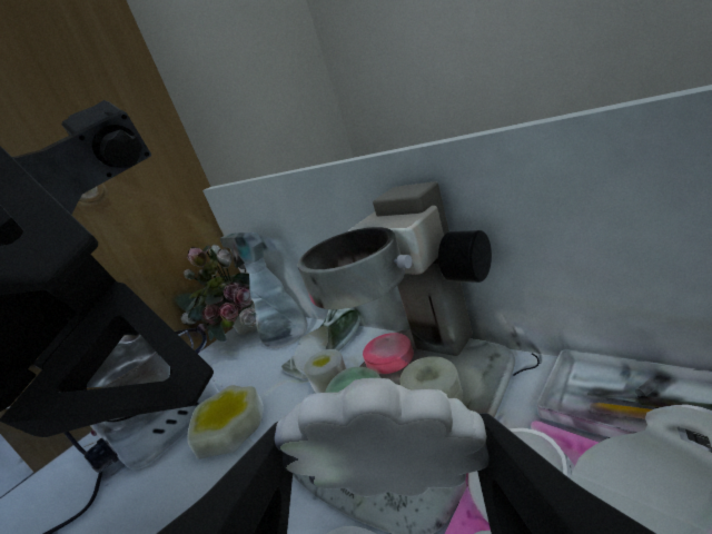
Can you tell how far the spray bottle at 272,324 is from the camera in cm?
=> about 61.5 centimeters
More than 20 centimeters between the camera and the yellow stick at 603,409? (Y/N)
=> Y
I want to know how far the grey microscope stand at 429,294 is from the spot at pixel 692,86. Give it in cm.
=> about 89.4 centimeters
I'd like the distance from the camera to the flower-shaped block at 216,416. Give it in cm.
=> about 47.9 centimeters
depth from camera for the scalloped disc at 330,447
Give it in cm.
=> about 8.5 centimeters
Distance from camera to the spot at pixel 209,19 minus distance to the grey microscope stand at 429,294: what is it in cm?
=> about 62.8 centimeters
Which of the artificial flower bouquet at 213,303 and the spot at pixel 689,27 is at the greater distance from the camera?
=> the spot at pixel 689,27
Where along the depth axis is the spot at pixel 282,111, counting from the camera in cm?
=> about 124.5 centimeters
